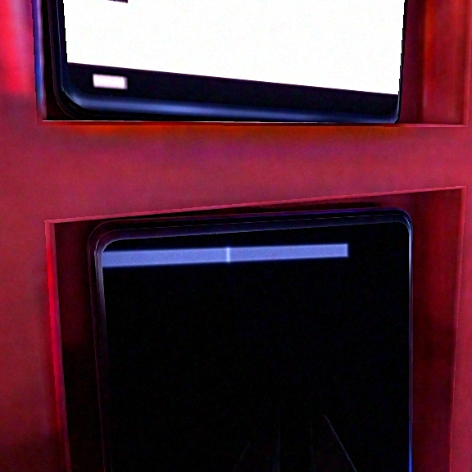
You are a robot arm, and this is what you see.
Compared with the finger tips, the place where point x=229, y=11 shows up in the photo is higher.
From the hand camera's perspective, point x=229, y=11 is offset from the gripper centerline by 4 in up.
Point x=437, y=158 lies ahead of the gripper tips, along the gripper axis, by 1 in.
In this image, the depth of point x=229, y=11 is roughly 4 in.
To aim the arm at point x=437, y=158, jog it 1 in to the right and 2 in up.
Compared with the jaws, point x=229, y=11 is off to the left.
